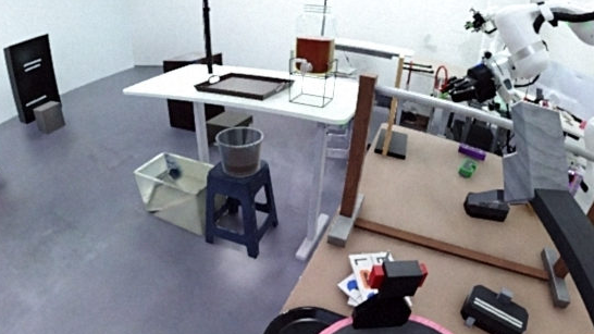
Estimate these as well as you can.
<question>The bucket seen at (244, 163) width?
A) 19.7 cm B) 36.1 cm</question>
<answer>A</answer>
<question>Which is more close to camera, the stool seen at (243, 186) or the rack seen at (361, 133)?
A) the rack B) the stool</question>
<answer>A</answer>
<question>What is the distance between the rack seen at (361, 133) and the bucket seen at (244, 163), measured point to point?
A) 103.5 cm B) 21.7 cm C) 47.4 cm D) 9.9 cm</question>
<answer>A</answer>
